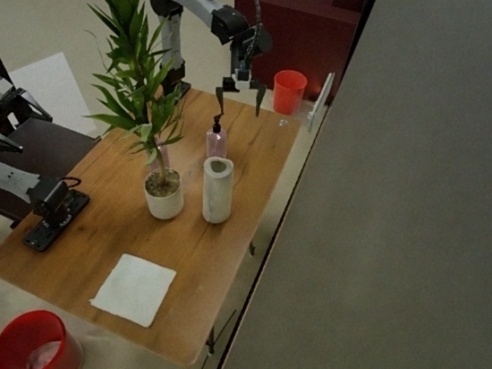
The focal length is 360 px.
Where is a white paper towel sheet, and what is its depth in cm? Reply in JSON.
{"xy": [129, 292], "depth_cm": 89.2}
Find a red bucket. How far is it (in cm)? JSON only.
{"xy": [292, 94], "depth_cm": 226.6}
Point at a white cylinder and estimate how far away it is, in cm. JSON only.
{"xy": [215, 184], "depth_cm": 90.1}
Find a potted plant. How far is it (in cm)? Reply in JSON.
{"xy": [131, 50], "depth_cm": 68.9}
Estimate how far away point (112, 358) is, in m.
1.454
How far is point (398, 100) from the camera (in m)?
2.573
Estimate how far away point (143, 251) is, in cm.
97.0
